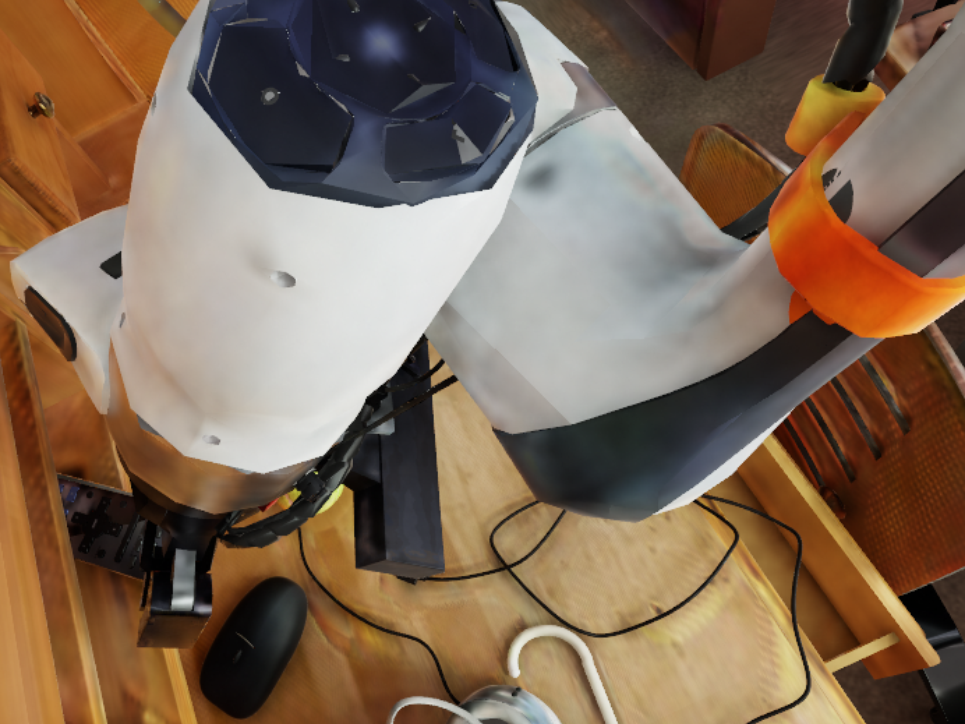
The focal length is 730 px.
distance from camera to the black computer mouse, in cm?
roughly 55.2 cm
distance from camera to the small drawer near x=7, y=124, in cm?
roughly 54.7 cm
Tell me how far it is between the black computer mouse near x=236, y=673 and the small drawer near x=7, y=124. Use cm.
roughly 44.6 cm
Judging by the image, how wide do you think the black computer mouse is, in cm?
roughly 6.1 cm
